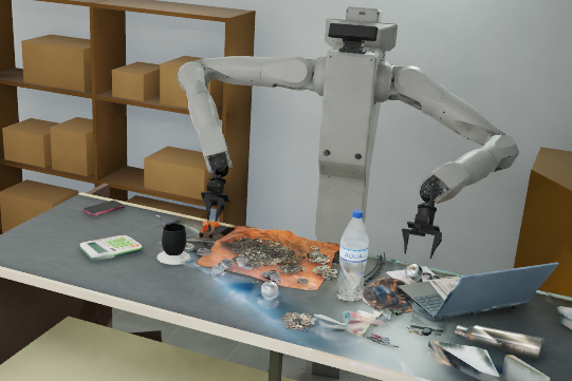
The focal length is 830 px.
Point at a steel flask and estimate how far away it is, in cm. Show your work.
Pixel: (511, 342)
Opposite edges: (453, 331), (542, 349)
Apparent size = √((542 − 453)² + (349 − 331)²) = 91 px
Actual size ≈ 24.1 cm
Distance from the camera = focal length × actual size ÷ apparent size = 830 × 24.1 ÷ 91 = 219.8 cm
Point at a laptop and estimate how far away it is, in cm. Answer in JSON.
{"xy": [468, 297], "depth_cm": 235.3}
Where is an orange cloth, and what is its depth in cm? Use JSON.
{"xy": [299, 247], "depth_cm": 288.3}
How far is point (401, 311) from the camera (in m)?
2.446
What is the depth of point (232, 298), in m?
2.514
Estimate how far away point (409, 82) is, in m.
3.076
